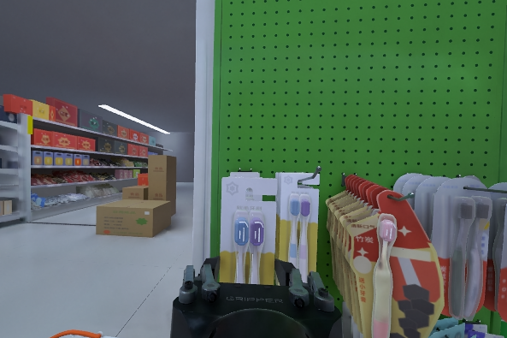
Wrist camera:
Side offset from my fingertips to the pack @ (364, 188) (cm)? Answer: 20.2 centimeters right
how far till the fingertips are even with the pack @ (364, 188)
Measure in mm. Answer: 76 millimeters
